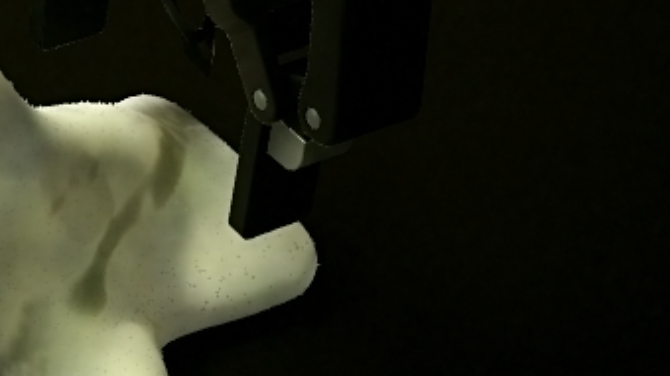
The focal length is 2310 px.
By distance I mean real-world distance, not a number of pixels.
> Please compute the straight-line distance between the point at (351, 195) and the point at (519, 22). Tell me briefly.
Straight line: 4.5 inches.
> Which sits closer to the camera, the point at (270, 313) or the point at (507, 93), in this frame? Tell me briefly.
Going with the point at (270, 313).
> Looking at this photo, what's the depth of the point at (284, 186)? Tell me briefly.
Around 22.3 inches.
> The point at (572, 282) or the point at (519, 22): which one is farther away from the camera? Answer in a sentence.
It's the point at (519, 22).
